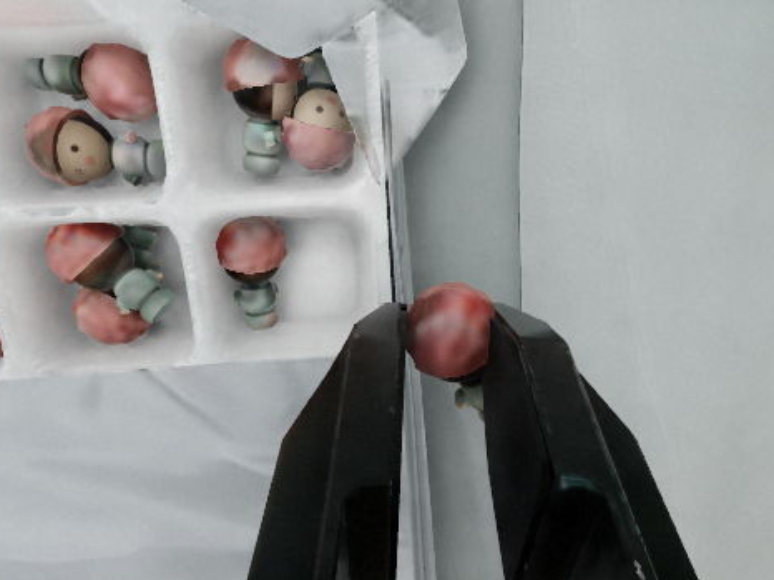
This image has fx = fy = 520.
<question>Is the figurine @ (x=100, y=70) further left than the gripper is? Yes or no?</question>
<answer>Yes.</answer>
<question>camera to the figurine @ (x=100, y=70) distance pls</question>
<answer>12.1 cm.</answer>
